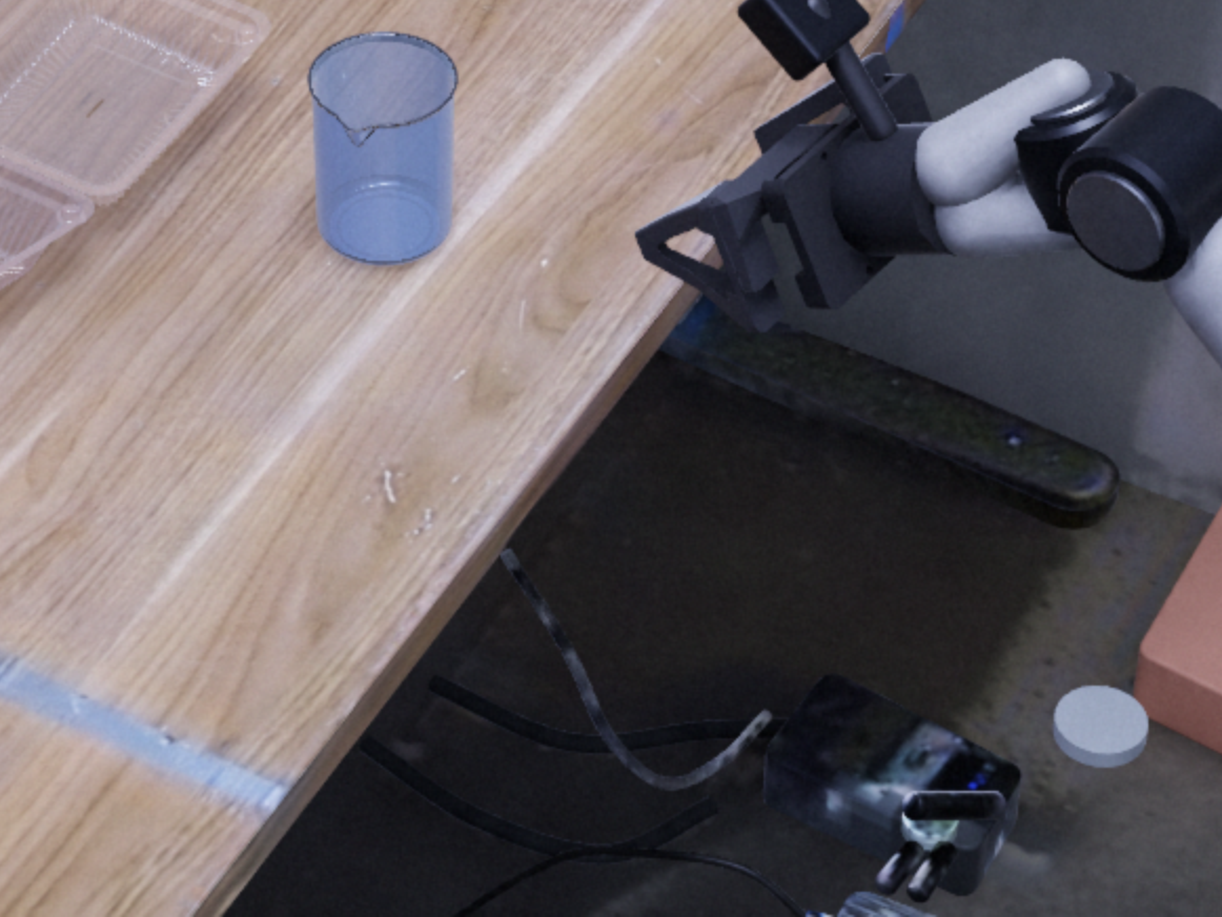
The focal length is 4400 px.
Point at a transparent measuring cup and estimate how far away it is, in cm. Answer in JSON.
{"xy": [388, 181], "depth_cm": 212.7}
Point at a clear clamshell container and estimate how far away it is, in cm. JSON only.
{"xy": [127, 32], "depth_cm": 229.5}
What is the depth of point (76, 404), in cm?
209.5
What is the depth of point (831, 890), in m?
2.980
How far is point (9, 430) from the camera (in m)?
2.082
